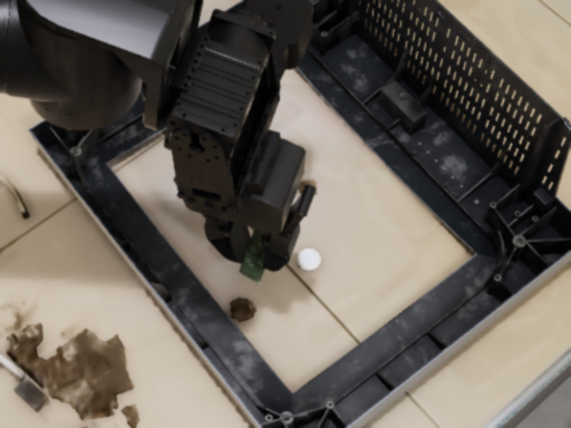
How far does the camera sit from the beige tube near (21,204)? A rough figure will do. 90 centimetres
How far back from the lens is the surface at (349,375)? A rough figure will do. 83 centimetres
Let me know the depth of the surface at (32,369). A rough figure will do. 83 centimetres
Compute the depth of the surface at (69,353) in camera coordinates. A rough figure will do. 84 centimetres
Measure the beige tube near (21,204) to the surface at (178,274), straight line. A rough figure will do. 16 centimetres
At what distance from the camera does the surface at (523,203) appear? A rough figure will do. 91 centimetres
What is the true 3D distance from the surface at (523,203) to the surface at (69,353)? A rough figure will do. 43 centimetres
